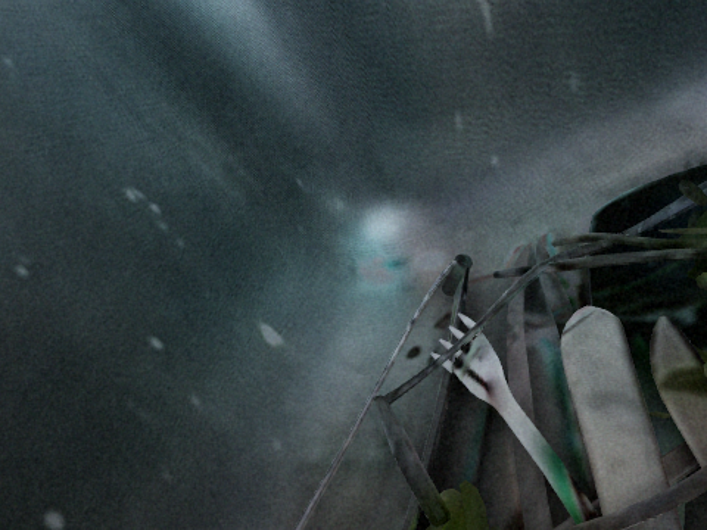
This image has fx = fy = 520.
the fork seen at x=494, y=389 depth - 0.17 m
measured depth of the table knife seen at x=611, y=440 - 0.14 m
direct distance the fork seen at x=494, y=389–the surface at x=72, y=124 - 0.19 m
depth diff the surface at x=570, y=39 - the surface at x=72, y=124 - 0.04 m
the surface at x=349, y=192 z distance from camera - 0.31 m
